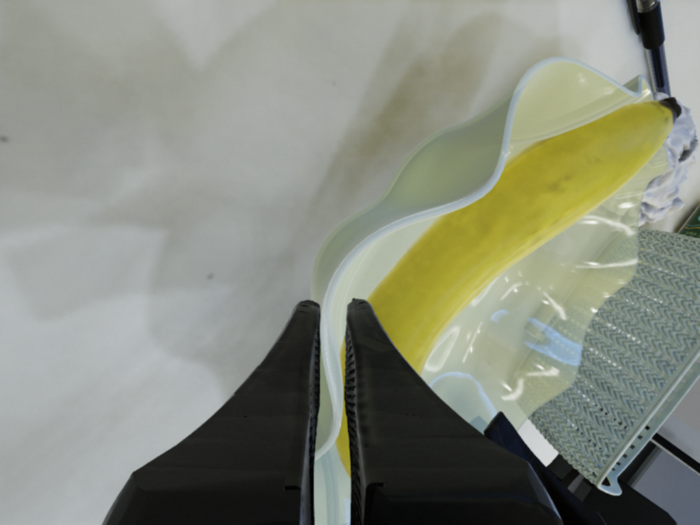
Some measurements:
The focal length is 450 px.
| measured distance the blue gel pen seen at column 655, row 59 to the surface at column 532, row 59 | 109mm |
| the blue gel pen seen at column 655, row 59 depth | 249mm |
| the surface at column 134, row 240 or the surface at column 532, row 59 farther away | the surface at column 532, row 59 |
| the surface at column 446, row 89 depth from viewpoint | 171mm |
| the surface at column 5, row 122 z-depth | 95mm |
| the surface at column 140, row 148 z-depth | 114mm |
